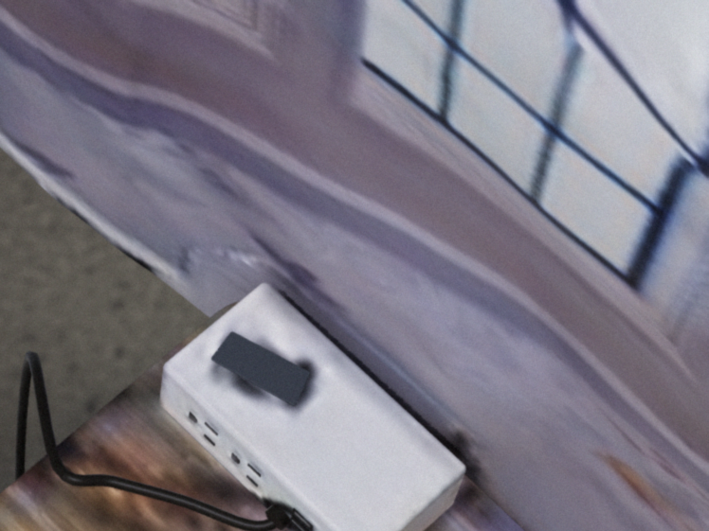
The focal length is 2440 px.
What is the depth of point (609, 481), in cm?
110.0
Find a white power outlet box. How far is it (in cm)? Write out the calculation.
Position in the image: (360, 451)
Endpoints: (251, 493), (366, 374)
Apparent size = √((366 − 251)² + (493 − 374)²) = 165 px
Real size ≈ 8.1 cm
Depth = focal length × real size / apparent size = 2440 × 8.1 / 165 = 119.8 cm
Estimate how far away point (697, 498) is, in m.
1.03
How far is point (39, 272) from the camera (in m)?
2.24
